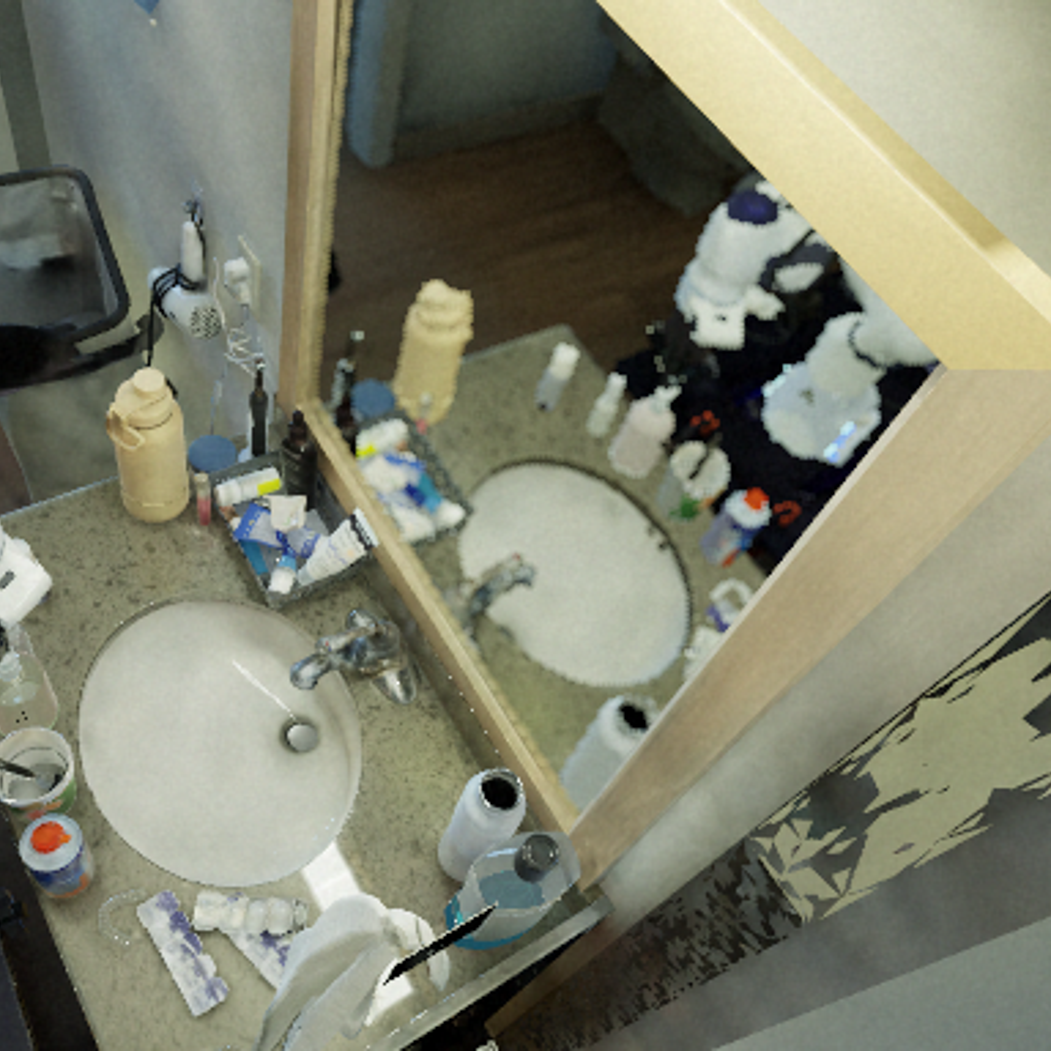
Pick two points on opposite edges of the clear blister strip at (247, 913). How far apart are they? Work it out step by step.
Real size ≈ 13.2 cm
Edge pixels: (194, 910), (306, 917)
Apparent size = √((306 - 194)² + (917 - 910)²) = 112 px
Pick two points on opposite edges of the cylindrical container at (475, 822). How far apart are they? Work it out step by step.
Real size ≈ 6.8 cm
Edge pixels: (454, 812), (505, 838)
Apparent size = √((505 - 454)² + (838 - 812)²) = 57 px
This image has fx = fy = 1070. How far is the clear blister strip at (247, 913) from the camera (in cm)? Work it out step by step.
Distance = focal length · real size / apparent size = 1070 · 13.2 / 112 = 126.1 cm
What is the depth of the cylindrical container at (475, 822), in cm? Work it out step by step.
Distance = focal length · real size / apparent size = 1070 · 6.8 / 57 = 127.6 cm
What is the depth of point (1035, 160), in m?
0.531
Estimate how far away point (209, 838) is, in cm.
145.7
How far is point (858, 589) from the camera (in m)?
0.713
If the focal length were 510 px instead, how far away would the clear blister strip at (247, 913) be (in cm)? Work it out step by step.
Distance = focal length · real size / apparent size = 510 · 13.2 / 112 = 60.1 cm
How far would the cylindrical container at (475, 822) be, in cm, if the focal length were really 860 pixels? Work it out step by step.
Distance = focal length · real size / apparent size = 860 · 6.8 / 57 = 102.6 cm
